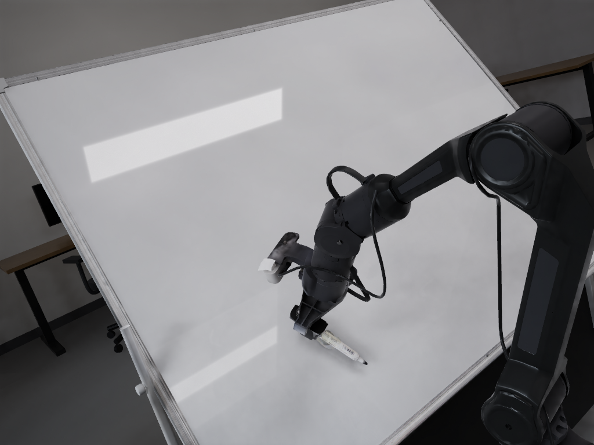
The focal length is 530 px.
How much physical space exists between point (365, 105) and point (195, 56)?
0.40 m

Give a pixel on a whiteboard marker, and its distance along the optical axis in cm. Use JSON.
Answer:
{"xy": [329, 343], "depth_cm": 91.4}

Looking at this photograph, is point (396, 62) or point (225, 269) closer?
point (225, 269)

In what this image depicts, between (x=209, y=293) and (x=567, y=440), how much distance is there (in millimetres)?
563

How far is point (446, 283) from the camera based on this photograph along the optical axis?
108.3 centimetres

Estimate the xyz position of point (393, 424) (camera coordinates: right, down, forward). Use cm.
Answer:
(16.4, 34.6, 90.3)

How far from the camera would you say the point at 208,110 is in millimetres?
1076

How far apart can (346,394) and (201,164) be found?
49.7 centimetres

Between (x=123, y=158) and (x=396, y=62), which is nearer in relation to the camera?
(x=123, y=158)

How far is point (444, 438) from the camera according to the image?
1.17 m

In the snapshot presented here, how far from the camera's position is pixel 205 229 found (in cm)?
95.0

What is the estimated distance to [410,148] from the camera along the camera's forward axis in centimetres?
122.7

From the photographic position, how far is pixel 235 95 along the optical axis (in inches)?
44.08

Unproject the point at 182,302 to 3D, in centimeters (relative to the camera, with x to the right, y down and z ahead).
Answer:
(-19.0, 13.3, 87.4)

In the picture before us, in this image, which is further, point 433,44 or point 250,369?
point 433,44

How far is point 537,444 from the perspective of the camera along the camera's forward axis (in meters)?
0.53

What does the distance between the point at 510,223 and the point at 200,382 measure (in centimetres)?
80.1

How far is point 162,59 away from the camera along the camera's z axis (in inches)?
43.14
